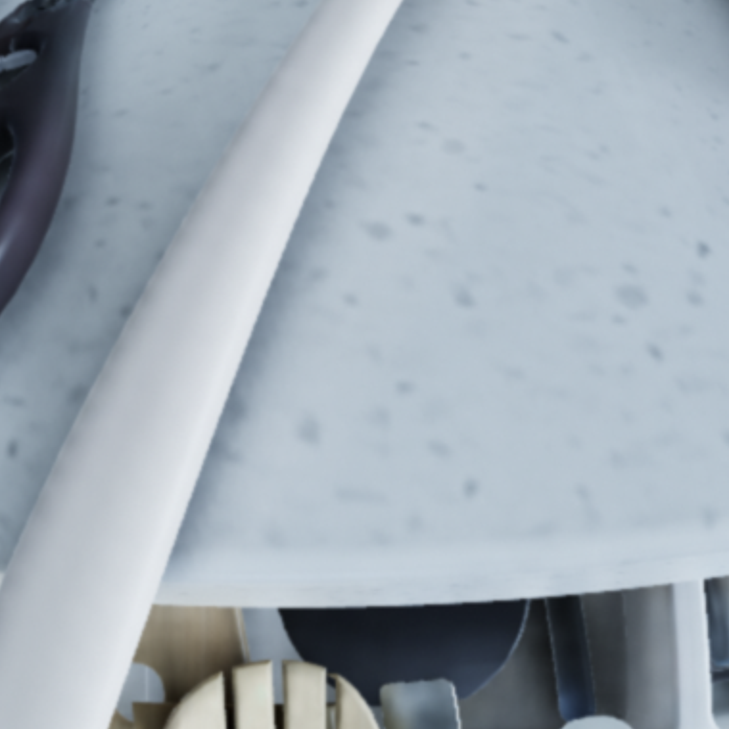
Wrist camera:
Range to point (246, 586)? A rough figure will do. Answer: 8 cm
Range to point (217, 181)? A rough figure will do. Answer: 9 cm
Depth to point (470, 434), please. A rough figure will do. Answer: 8 cm
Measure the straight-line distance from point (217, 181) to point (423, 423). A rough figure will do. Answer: 4 cm
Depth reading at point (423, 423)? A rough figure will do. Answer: 8 cm
